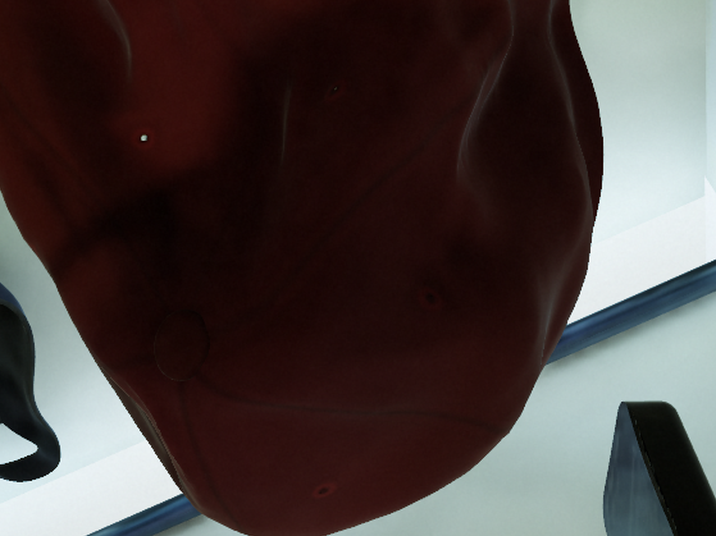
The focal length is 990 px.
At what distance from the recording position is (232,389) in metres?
0.194

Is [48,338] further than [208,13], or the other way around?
[48,338]

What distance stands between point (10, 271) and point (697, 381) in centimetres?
35.5

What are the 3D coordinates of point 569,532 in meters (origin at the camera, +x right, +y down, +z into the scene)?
(0.109, 0.137, 0.508)

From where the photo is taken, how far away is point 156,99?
9.40 inches

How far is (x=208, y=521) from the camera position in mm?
585

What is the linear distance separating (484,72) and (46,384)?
397 mm

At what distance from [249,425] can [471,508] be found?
1.155 ft

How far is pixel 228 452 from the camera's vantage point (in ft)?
0.683

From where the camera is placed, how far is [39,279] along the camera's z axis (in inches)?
18.76

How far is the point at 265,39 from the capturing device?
220mm

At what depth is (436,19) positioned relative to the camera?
0.202 meters

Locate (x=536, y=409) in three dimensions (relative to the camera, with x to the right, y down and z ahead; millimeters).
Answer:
(99, 79, 548)

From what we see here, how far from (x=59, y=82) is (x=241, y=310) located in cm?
8.8

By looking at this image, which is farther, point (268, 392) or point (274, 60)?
point (274, 60)

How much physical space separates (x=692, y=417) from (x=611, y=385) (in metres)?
0.045

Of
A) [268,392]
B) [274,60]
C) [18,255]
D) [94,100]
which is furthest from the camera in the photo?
[18,255]

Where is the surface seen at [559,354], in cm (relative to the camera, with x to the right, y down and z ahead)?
(11.3, 4.9, 55.4)

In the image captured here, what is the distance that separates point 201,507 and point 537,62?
0.139m

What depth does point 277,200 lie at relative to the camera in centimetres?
21.3

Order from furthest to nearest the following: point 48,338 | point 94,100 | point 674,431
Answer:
1. point 48,338
2. point 94,100
3. point 674,431

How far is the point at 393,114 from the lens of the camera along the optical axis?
19.1cm

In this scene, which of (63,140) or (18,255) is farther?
(18,255)
